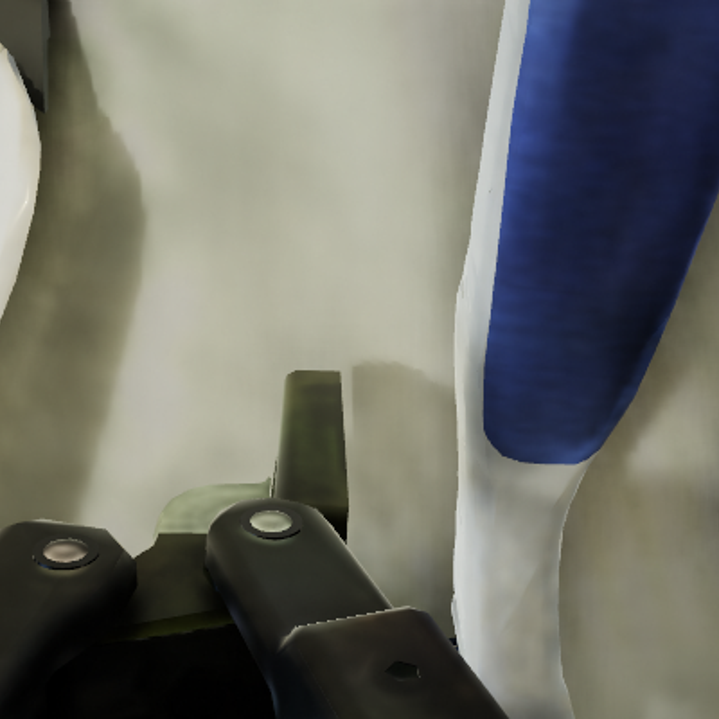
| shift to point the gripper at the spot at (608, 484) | Right by 13 millimeters / down by 12 millimeters. |
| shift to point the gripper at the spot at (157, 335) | Left by 49 millimeters / up by 8 millimeters. |
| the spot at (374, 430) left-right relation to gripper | Left. |
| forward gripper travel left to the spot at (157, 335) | 14 millimeters. |
